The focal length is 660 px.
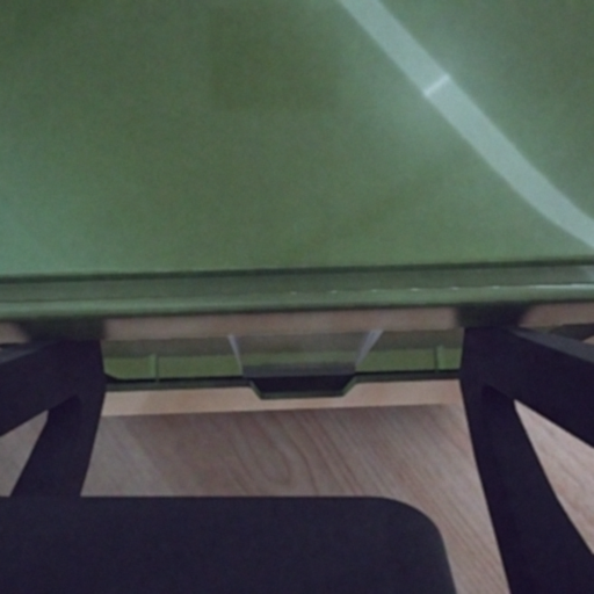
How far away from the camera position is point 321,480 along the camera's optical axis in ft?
0.798

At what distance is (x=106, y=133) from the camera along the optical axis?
0.331ft

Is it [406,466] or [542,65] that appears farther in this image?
[406,466]

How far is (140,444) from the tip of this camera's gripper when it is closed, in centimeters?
13.9

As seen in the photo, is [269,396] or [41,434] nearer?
[41,434]

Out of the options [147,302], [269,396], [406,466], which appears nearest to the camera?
[147,302]

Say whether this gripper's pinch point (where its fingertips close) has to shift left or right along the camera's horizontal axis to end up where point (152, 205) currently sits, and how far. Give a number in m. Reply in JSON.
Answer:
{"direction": "left", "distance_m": 0.018}

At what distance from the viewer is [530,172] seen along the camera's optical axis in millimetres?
100

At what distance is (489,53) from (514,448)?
64 millimetres

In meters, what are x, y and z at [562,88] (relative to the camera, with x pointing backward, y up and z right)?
(-0.104, 0.033, 0.042)

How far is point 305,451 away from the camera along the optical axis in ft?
0.809

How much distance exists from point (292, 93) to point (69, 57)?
0.118ft

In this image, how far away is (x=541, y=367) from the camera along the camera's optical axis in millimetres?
88

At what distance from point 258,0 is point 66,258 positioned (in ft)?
0.170

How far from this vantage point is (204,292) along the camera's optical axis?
9.7 cm

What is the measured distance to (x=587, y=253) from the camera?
97mm

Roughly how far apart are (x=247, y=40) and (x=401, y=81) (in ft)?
0.084

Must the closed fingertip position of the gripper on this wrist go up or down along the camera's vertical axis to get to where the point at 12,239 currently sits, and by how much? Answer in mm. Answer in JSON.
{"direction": "up", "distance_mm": 19}

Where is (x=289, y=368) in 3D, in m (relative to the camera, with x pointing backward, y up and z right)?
(-0.205, -0.022, -0.002)

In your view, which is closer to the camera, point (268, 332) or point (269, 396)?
point (268, 332)

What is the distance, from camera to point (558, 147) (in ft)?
0.333

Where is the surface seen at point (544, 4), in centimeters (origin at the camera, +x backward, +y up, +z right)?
(-10.8, 4.8, 4.1)

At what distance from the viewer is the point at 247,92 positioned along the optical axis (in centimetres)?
10.3

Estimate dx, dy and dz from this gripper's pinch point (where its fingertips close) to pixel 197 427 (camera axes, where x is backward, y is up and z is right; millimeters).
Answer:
(-122, -38, -34)

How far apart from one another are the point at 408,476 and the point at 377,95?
173mm

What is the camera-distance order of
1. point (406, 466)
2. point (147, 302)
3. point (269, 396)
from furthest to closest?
point (406, 466)
point (269, 396)
point (147, 302)

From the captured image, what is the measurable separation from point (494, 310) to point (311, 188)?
33mm
